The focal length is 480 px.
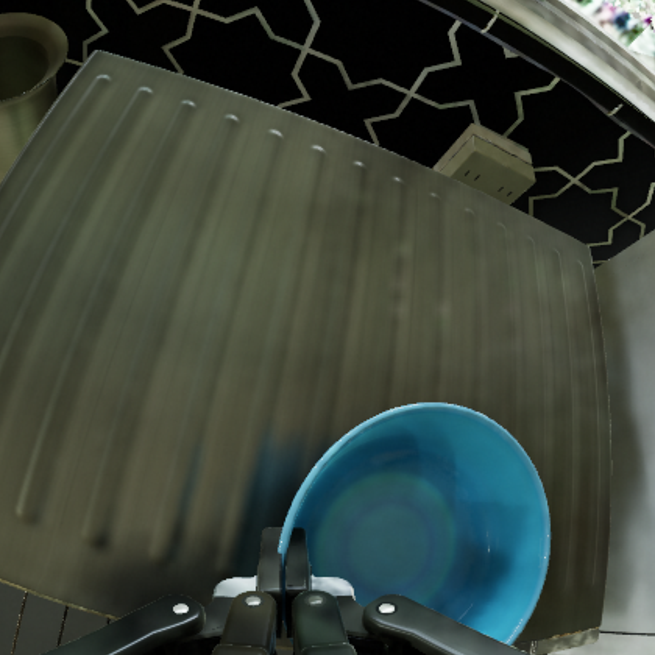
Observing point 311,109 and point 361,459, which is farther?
point 311,109

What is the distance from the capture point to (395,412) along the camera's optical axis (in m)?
0.169

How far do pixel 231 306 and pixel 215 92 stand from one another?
0.146 m

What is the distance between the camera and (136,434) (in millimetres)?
189

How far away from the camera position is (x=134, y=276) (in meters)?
0.211

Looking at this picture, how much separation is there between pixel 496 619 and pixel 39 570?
0.612 ft

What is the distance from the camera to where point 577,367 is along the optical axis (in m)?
0.307

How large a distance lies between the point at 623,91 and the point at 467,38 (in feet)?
0.577

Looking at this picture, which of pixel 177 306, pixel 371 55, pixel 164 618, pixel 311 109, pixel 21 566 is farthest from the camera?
pixel 311 109

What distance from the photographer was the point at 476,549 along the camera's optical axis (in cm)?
20.0

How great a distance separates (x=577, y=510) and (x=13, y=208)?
1.204 ft

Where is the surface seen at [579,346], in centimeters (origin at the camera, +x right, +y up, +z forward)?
(18.1, -1.9, 31.5)

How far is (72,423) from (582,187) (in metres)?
0.536

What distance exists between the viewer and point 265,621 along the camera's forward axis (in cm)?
10.6

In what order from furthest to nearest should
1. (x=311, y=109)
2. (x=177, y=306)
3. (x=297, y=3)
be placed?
(x=311, y=109) > (x=297, y=3) > (x=177, y=306)

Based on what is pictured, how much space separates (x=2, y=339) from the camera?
176 mm

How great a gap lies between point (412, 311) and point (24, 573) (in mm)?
232

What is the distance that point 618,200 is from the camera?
0.486 m

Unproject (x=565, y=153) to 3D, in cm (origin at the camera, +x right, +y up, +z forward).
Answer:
(25.5, 17.4, 44.1)

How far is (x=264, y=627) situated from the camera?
0.103 meters

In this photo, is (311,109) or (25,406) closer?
(25,406)

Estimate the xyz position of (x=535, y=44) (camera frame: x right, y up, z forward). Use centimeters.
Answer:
(18.4, 23.2, 33.2)

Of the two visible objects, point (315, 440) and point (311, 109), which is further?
point (311, 109)
